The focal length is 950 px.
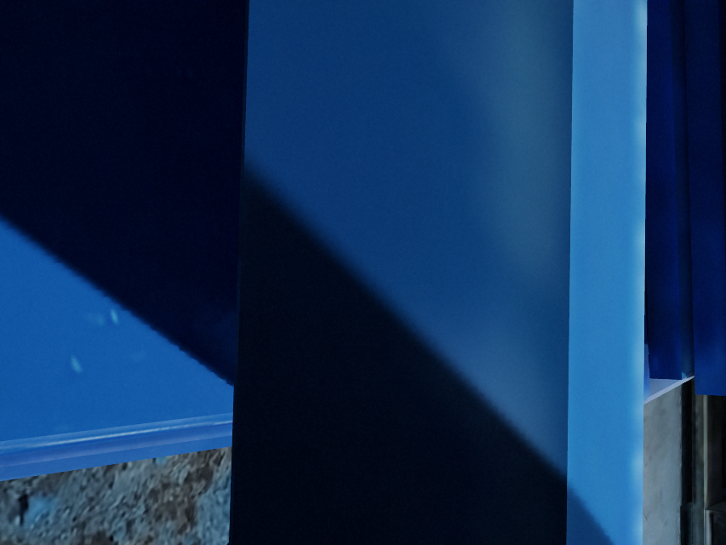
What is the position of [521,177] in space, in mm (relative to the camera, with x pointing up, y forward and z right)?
(6, 64, 11)

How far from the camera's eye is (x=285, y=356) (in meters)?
0.063

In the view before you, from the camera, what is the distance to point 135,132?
45.5 cm

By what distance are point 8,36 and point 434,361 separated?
0.388m

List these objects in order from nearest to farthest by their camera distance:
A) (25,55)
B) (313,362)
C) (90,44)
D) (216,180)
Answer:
(313,362) → (25,55) → (90,44) → (216,180)

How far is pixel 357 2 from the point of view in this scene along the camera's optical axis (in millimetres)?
64

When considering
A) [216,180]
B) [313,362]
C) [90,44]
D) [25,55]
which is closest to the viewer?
[313,362]

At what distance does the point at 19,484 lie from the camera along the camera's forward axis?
2.045 ft

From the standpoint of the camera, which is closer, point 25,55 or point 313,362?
point 313,362

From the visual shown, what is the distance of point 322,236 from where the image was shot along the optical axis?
63mm

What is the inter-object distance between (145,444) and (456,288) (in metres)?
0.455

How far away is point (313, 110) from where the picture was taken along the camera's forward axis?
0.209 ft

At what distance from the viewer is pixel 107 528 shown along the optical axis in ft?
2.252

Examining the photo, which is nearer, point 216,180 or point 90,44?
point 90,44

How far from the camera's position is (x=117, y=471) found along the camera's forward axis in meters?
0.690

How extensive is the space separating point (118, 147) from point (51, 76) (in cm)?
4.5

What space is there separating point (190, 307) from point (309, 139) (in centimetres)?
42.5

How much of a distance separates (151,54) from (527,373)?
43.2cm

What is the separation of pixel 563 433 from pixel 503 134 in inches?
0.81

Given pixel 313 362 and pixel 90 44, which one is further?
pixel 90 44

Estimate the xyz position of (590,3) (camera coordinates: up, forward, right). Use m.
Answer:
(0.019, 0.066, 0.016)

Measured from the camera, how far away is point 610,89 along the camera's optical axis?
0.068 m

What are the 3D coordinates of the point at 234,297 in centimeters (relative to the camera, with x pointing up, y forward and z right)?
(-1.3, 50.5, -6.8)
